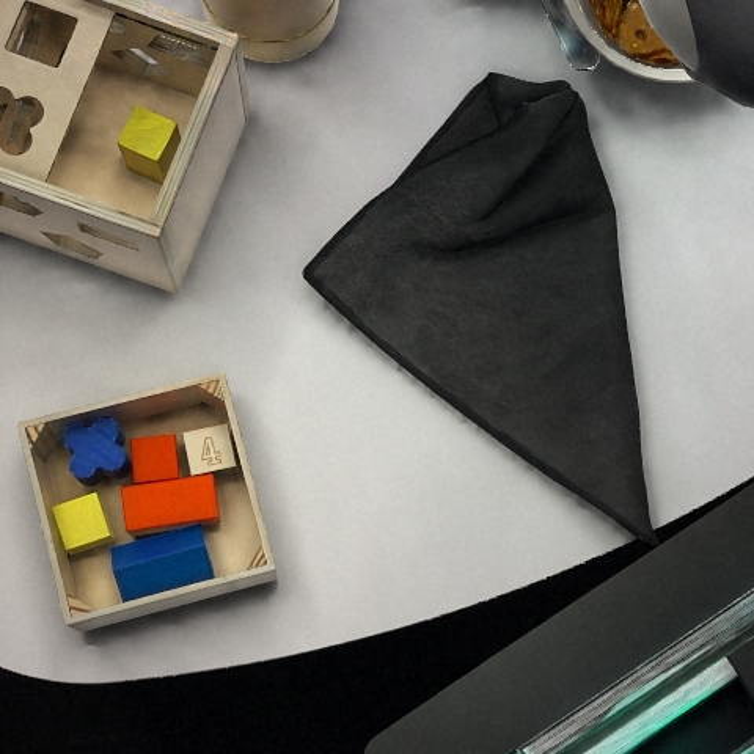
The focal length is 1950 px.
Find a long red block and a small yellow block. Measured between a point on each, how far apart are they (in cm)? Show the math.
Long red block: at (143, 519), depth: about 124.4 cm
Small yellow block: at (91, 519), depth: about 124.0 cm
Offset in the image plane: about 3.2 cm
Depth offset = 124.4 - 124.0 = 0.4 cm
Straight-line distance = sqrt(offset in the image plane^2 + depth offset^2) = sqrt(3.2^2 + 0.4^2) = 3.2 cm
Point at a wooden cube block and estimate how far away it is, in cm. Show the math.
Position in the image: (215, 448)
Edges: (187, 457), (233, 447)
Span in pixels = sqrt((233 - 187)^2 + (457 - 447)^2) = 47 px
Actual span: about 3.0 cm
Depth = focal length * actual span / span in pixels = 1950 * 3.0 / 47 = 124.5 cm
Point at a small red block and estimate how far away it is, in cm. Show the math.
Position in the image: (165, 457)
Edges: (132, 462), (180, 456)
Span in pixels = sqrt((180 - 132)^2 + (462 - 456)^2) = 48 px
Actual span: about 3.1 cm
Depth = focal length * actual span / span in pixels = 1950 * 3.1 / 48 = 125.9 cm
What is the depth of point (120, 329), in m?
1.30
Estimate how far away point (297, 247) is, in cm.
132.6
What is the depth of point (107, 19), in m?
1.21
